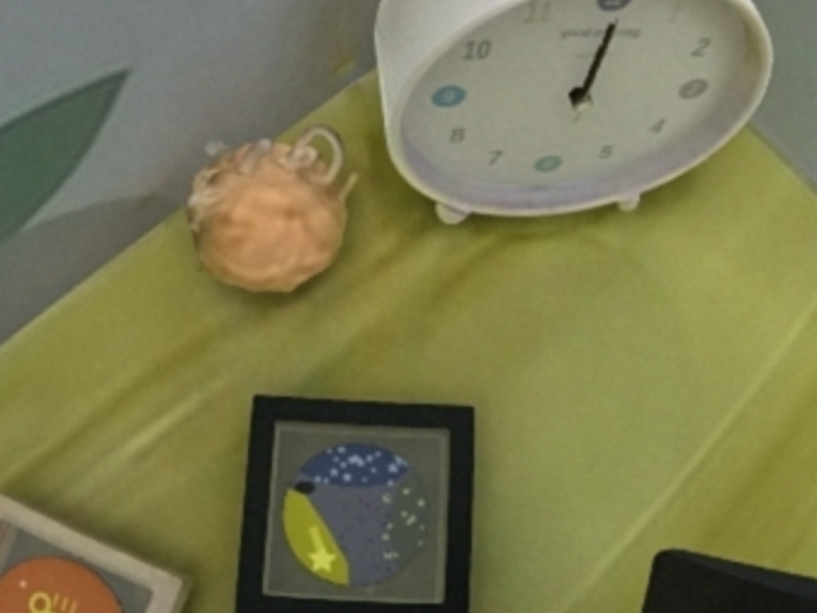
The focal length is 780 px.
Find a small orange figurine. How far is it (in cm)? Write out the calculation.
Pixel: (261, 190)
Edge pixels: (187, 226), (345, 201)
Span in the image = sqrt((345 - 187)**2 + (226 - 201)**2) = 160 px
Real span ~ 5.1 cm
Depth = focal length * real span / span in the image = 780 * 5.1 / 160 = 24.9 cm
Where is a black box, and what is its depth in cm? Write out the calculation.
Pixel: (419, 463)
Edge pixels: (243, 507), (471, 518)
Span in the image = sqrt((471 - 243)**2 + (518 - 507)**2) = 228 px
Real span ~ 6.7 cm
Depth = focal length * real span / span in the image = 780 * 6.7 / 228 = 22.9 cm
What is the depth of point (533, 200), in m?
0.269
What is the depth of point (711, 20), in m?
0.194
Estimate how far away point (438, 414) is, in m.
0.226
